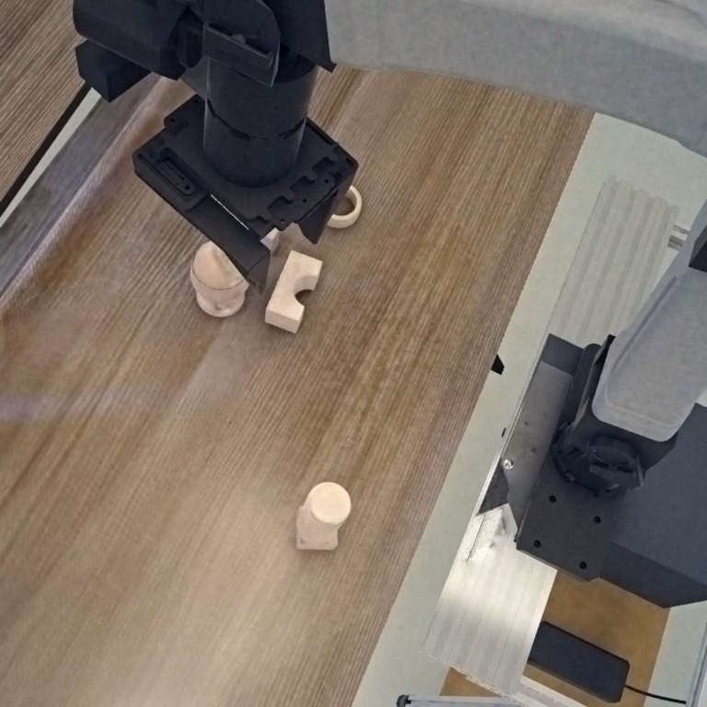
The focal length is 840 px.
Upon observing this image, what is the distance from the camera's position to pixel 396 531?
68.9cm

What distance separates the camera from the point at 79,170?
760 mm

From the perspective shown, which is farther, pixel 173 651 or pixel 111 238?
pixel 111 238

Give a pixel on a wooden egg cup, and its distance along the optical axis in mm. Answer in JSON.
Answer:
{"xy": [229, 302], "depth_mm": 730}

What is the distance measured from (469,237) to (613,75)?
1.559 feet

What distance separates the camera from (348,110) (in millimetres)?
838

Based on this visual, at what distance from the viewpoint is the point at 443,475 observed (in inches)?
28.03

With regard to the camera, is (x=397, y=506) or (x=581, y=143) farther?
(x=581, y=143)

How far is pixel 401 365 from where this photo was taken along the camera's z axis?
2.440 feet

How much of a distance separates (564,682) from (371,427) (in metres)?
0.69

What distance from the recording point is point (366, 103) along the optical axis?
2.769 ft

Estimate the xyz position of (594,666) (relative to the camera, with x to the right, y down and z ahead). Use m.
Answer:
(0.336, 0.436, 1.176)

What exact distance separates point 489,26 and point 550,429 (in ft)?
1.50

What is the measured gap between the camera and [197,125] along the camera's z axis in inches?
20.10

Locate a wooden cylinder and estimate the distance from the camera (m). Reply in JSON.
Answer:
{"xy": [320, 517], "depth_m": 0.561}

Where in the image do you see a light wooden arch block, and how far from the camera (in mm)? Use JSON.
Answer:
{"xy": [283, 316], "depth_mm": 713}

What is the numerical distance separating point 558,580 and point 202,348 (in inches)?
30.08

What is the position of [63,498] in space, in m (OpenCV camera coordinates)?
(-0.227, 0.114, 0.660)

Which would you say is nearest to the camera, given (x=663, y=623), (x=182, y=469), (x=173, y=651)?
(x=173, y=651)

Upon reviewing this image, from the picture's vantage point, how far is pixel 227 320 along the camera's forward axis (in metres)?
0.74
